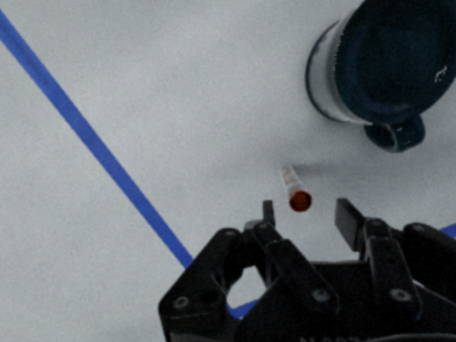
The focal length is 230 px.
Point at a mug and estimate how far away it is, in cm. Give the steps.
Pixel: (346, 67)
Opposite edges: (332, 25), (450, 86)
Apparent span = √((450 - 332)² + (86 - 25)²) = 133 px
True span ≈ 10.2 cm
Distance from the camera = focal length × true span / apparent span = 230 × 10.2 / 133 = 17.6 cm
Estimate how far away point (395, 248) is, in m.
0.096
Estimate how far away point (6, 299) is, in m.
0.405
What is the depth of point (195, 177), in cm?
30.3
